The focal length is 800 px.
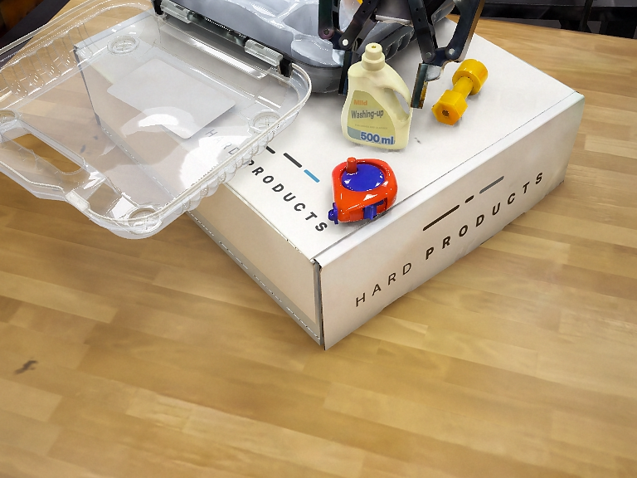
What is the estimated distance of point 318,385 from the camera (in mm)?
683

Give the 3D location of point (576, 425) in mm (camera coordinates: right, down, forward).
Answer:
(208, 150, 647)

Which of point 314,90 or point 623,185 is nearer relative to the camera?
point 314,90

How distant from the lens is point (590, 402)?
0.660 metres

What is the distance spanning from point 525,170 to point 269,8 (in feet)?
1.009

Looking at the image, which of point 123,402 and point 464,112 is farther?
point 464,112

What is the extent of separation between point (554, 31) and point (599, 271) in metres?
0.404

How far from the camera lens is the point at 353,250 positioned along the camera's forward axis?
25.32 inches

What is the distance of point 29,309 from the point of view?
75.5 centimetres

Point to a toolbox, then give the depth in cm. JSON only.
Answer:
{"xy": [143, 136], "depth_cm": 73.7}

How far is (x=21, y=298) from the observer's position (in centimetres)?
76.5

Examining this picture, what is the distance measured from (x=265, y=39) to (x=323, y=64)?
90 millimetres

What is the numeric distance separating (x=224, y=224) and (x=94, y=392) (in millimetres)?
188

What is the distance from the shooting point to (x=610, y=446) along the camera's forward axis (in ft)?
2.077

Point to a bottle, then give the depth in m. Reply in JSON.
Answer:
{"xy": [376, 126], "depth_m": 0.699}

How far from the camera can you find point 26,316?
0.749 metres

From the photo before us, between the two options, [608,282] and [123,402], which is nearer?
[123,402]

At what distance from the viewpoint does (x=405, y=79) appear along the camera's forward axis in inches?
30.98

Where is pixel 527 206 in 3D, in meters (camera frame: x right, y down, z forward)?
(0.210, -0.033, 0.804)
